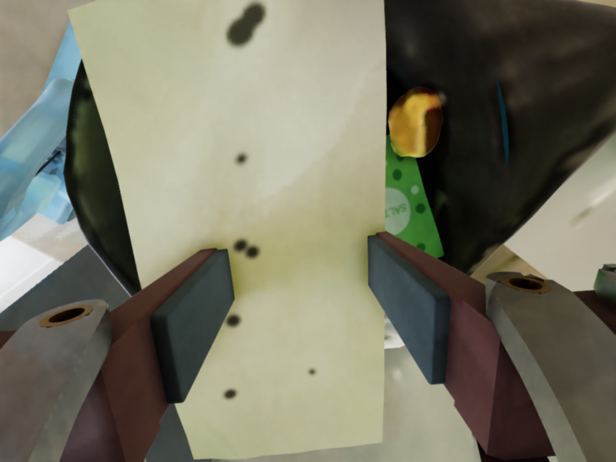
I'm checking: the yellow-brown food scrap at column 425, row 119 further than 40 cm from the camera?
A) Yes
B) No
B
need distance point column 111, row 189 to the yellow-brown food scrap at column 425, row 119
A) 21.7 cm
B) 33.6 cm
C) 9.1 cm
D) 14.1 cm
A
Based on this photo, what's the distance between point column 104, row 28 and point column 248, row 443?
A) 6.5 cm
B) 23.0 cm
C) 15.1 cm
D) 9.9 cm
C
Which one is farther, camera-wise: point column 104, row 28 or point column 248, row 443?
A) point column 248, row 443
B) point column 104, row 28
A
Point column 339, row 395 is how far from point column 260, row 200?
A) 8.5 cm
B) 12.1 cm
A
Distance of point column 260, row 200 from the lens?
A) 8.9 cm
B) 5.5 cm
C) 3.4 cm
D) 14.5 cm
A
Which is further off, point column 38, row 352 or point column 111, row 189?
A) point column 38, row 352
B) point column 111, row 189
B
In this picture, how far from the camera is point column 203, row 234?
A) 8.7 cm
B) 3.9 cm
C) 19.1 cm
A
